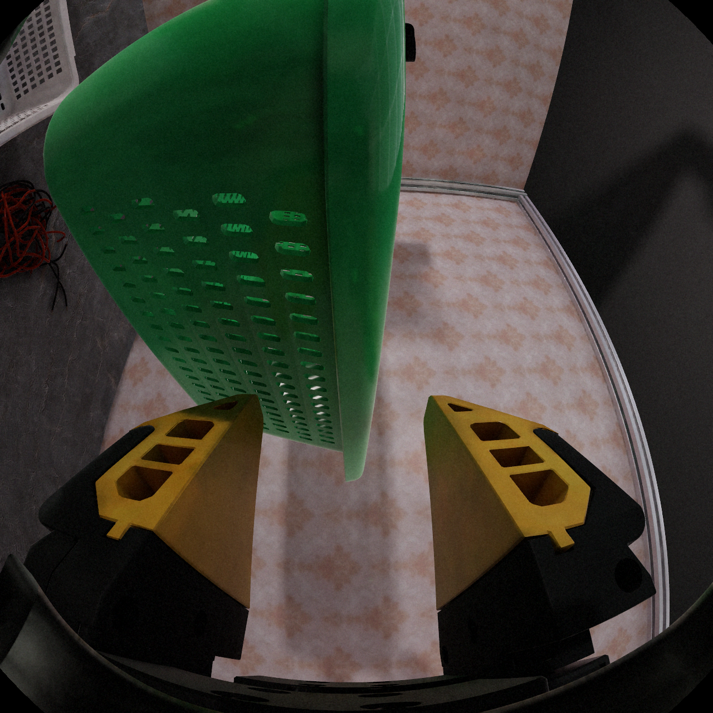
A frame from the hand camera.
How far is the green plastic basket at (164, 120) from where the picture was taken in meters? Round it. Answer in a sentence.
The distance from the camera to the green plastic basket at (164, 120) is 0.04 m.
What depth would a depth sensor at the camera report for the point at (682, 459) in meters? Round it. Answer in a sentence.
From where the picture was taken, the point at (682, 459) is about 0.98 m away.
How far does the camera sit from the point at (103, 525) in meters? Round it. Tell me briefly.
The camera depth at the point at (103, 525) is 0.03 m.
